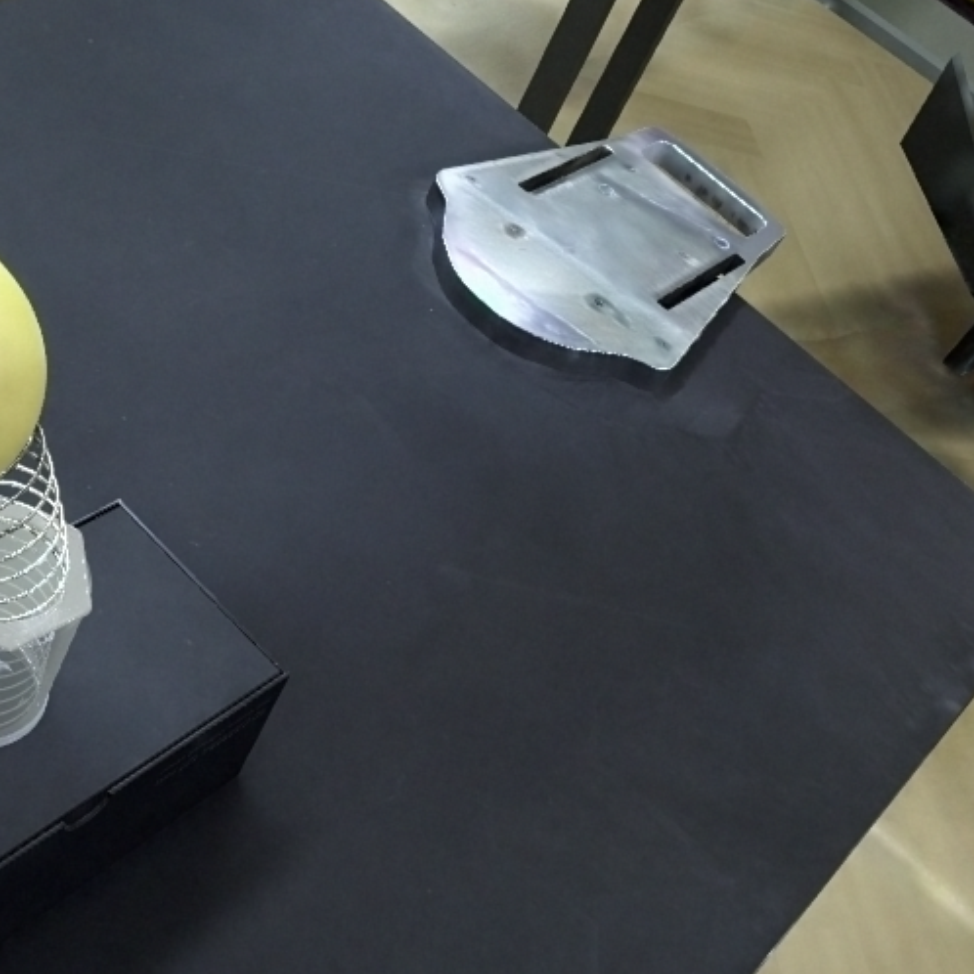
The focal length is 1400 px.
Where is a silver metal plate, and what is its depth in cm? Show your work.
Location: (540, 274)
Opposite edges: (492, 160), (701, 336)
Span in the image = √((701 - 492)² + (336 - 160)²) = 273 px
Real span ≈ 17.4 cm
Distance = focal length × real span / span in the image = 1400 × 17.4 / 273 = 89.2 cm
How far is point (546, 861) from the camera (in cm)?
61.1
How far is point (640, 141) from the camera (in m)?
0.951
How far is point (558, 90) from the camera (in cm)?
199.9
